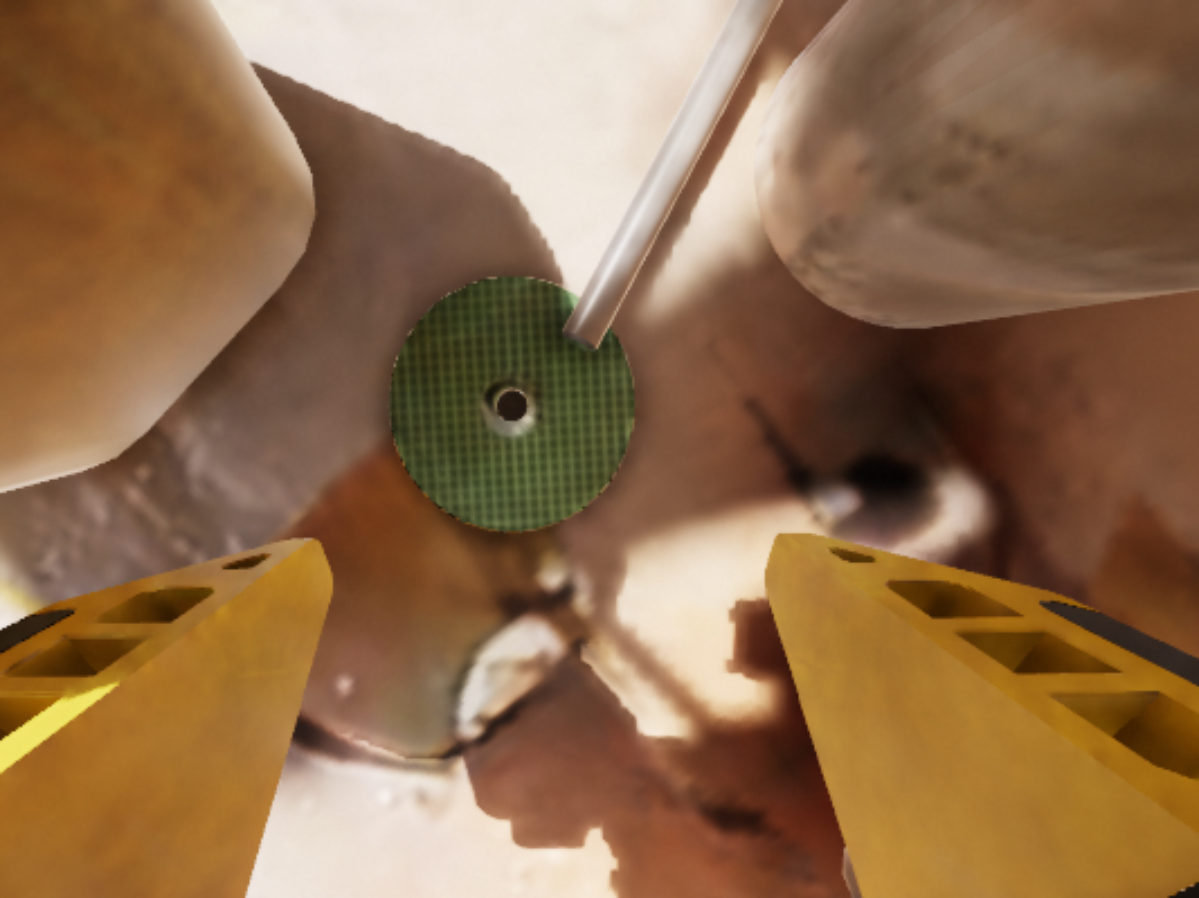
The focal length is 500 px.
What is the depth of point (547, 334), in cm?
14.6
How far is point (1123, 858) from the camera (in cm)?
3.9
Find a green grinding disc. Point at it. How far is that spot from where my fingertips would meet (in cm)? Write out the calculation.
Where the fingertips would meet: at (543, 558), depth ≈ 9.7 cm
Green grinding disc: at (565, 467), depth ≈ 14.7 cm
Forward = object depth − fingertip depth = 14.7 − 9.7 = 5.0 cm
Right of the fingertips ≈ 0.7 cm
Down from the fingertips ≈ -1.6 cm
Straight-line distance = √(forward² + right² + down²) = √(5.0² + 0.7² + (-1.6)²) = 5.3 cm
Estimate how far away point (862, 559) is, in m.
0.081
